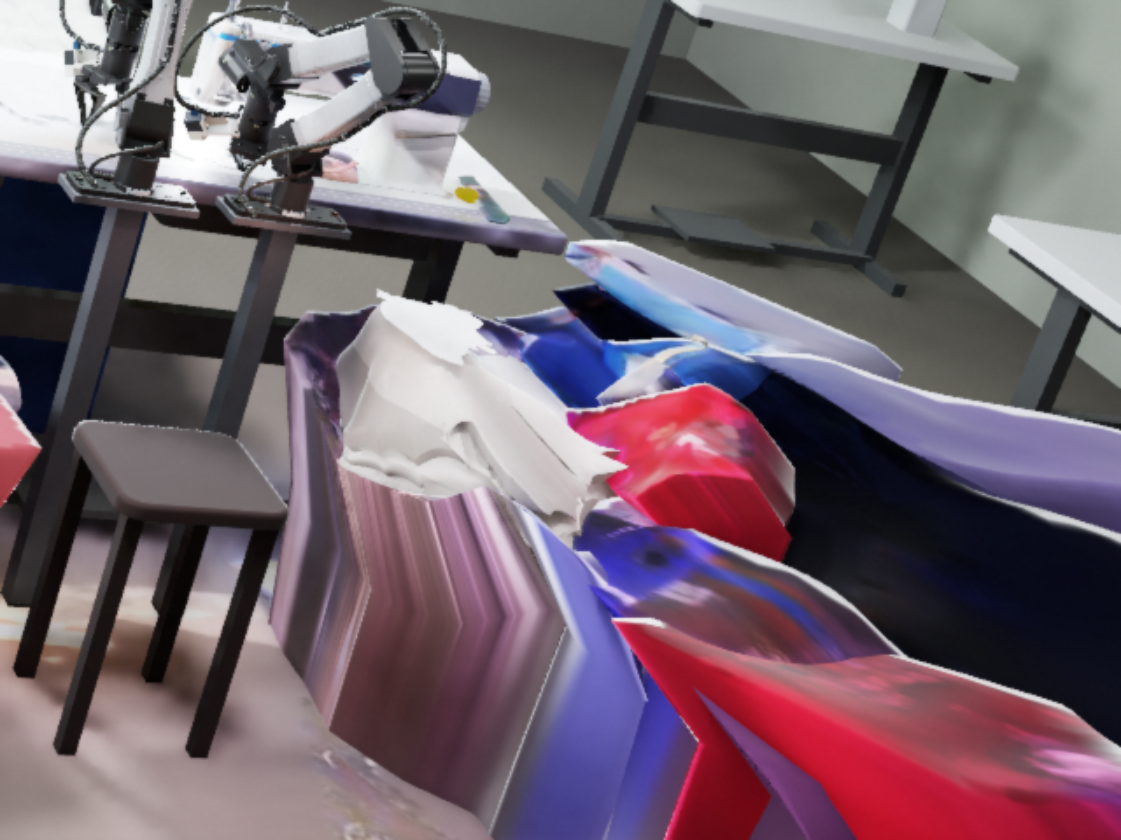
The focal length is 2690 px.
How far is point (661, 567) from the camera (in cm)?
419.3
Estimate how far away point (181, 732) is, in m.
4.274
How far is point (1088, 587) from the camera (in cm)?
447.9
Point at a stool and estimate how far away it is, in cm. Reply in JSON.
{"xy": [174, 478], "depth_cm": 405.2}
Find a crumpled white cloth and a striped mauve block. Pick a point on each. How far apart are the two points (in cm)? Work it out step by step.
Crumpled white cloth: pixel (524, 454), depth ≈ 428.8 cm
Striped mauve block: pixel (363, 615), depth ≈ 435.2 cm
Gap in the image plane ≈ 37.0 cm
Depth gap = 435.2 − 428.8 = 6.4 cm
Total distance = √(gap in the image plane² + depth gap²) = √(37.0² + 6.4²) = 37.5 cm
